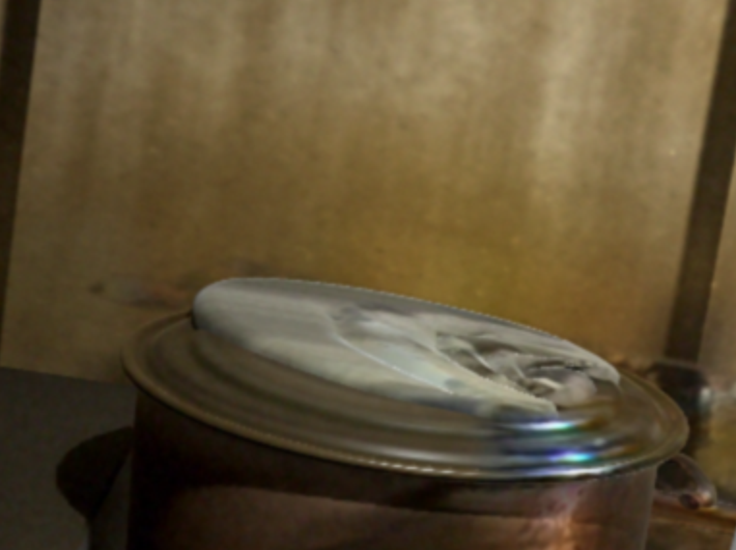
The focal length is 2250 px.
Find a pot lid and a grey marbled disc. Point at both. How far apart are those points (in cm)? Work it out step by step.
Pot lid: pixel (522, 450), depth: about 150.5 cm
Grey marbled disc: pixel (383, 354), depth: about 162.4 cm
Offset across the image: about 11.9 cm
Depth offset = 162.4 - 150.5 = 11.9 cm
Distance = sqrt(offset across the image^2 + depth offset^2) = sqrt(11.9^2 + 11.9^2) = 16.8 cm
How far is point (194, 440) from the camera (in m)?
1.520
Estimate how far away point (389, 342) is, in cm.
164.9
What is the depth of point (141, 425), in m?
1.586
